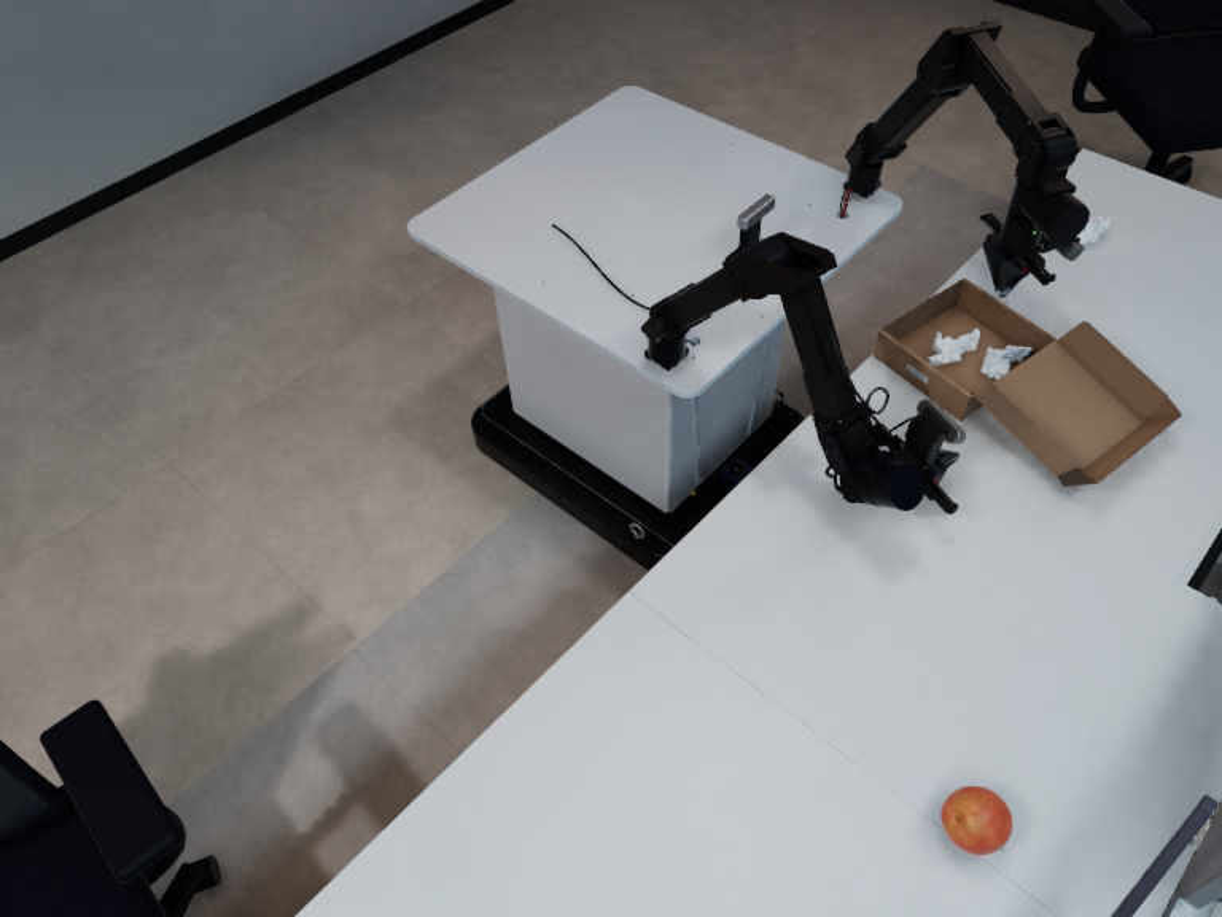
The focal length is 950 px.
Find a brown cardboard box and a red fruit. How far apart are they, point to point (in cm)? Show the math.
Brown cardboard box: at (1046, 397), depth ≈ 144.6 cm
Red fruit: at (965, 822), depth ≈ 102.9 cm
Gap in the image plane ≈ 56.1 cm
Depth gap = 144.6 − 102.9 = 41.7 cm
Straight-line distance = √(gap in the image plane² + depth gap²) = √(56.1² + 41.7²) = 69.9 cm
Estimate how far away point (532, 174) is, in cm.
194.5
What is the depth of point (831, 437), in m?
1.25
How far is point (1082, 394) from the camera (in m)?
1.46
